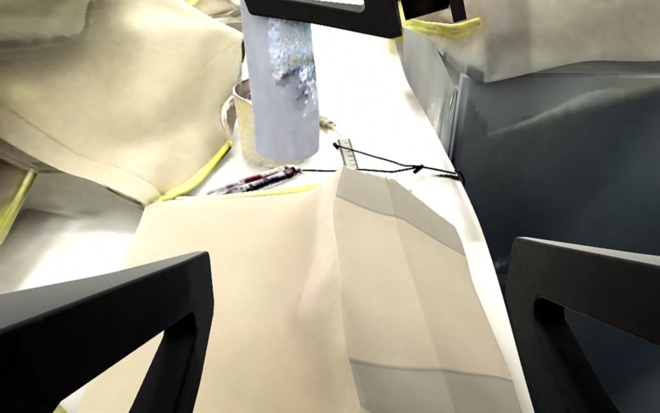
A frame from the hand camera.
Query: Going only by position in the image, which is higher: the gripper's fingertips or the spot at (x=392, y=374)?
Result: the gripper's fingertips
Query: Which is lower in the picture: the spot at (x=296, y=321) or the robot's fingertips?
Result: the spot at (x=296, y=321)
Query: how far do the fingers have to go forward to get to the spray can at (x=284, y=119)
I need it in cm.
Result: roughly 20.1 cm
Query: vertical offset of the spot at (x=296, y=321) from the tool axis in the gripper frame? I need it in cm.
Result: down 14.7 cm
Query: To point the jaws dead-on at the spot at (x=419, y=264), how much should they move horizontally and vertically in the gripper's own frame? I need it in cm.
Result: right 6.4 cm and down 14.3 cm
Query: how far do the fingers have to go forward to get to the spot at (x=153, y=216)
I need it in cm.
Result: roughly 36.0 cm
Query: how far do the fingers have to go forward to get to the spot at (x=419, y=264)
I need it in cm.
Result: roughly 26.5 cm
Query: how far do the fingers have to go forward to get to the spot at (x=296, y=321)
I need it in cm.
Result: roughly 19.4 cm
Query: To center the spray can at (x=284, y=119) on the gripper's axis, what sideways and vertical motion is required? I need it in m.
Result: left 0.032 m and down 0.013 m
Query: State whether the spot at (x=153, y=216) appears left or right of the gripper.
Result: left
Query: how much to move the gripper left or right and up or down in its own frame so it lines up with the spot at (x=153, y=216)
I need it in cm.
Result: left 17.4 cm and down 14.4 cm
